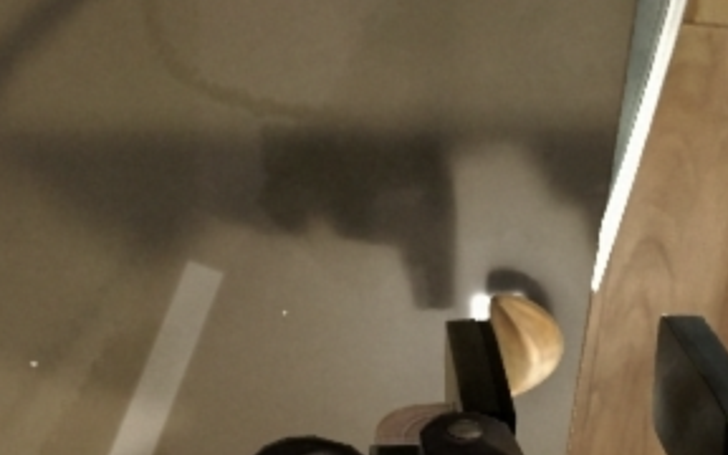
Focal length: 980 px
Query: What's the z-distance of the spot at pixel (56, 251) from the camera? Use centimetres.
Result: 19 centimetres.
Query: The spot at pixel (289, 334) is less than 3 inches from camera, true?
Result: Nope.
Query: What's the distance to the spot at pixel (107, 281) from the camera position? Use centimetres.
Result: 19 centimetres.
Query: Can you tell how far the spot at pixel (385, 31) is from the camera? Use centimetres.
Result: 18 centimetres.
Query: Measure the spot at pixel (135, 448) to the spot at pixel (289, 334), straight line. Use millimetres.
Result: 40 millimetres.
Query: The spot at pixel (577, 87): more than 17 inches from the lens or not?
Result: Nope.
